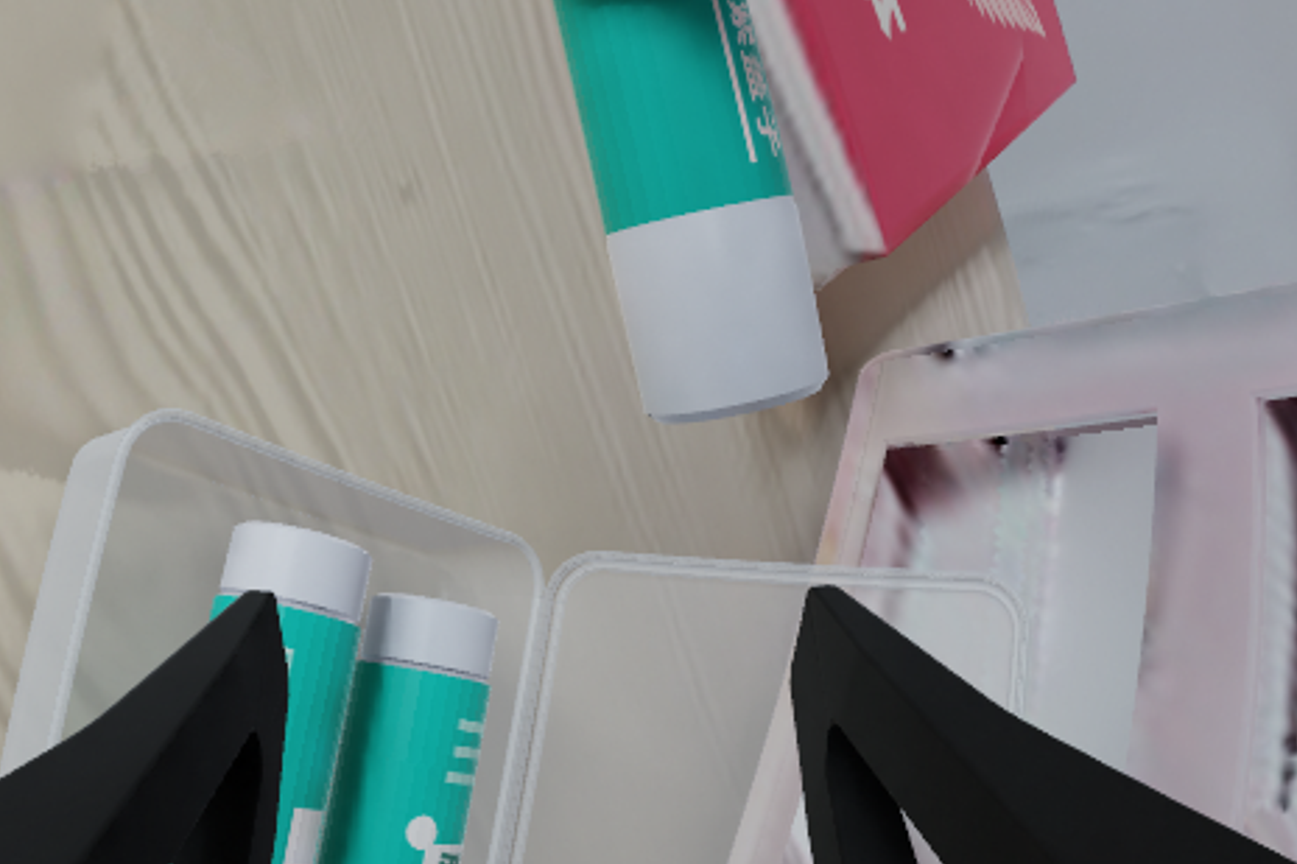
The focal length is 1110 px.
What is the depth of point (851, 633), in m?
0.09
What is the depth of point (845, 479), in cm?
31.7
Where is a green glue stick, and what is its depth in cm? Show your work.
Pixel: (714, 130)
Edges: (595, 190), (782, 148)
Apparent size = √((782 − 595)² + (190 − 148)²) = 192 px
True size ≈ 2.4 cm
Distance from the camera = focal length × true size ÷ apparent size = 1110 × 2.4 ÷ 192 = 13.9 cm
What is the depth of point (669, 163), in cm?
13.1
